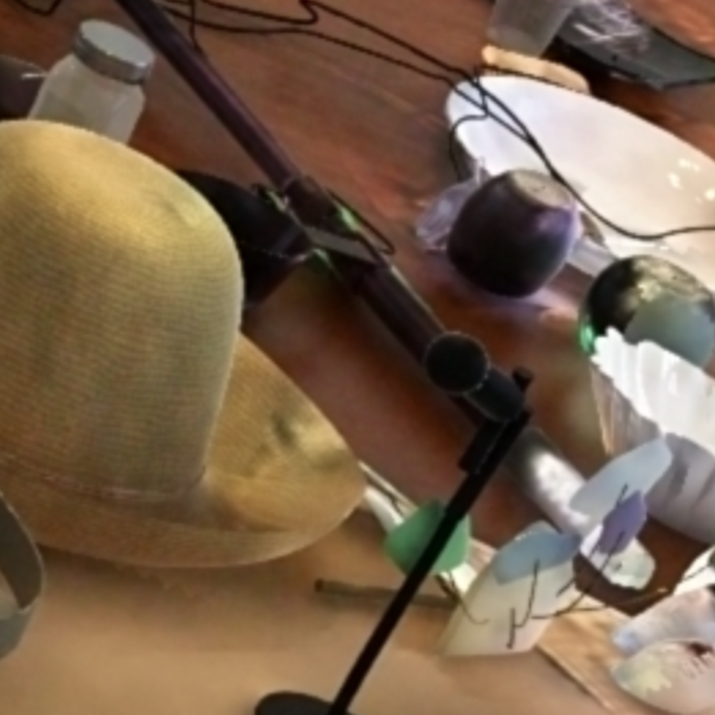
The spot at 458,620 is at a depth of 10.5 ft.
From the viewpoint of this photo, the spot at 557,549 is 10.4 ft away.
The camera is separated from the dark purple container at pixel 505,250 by 11.9 ft.
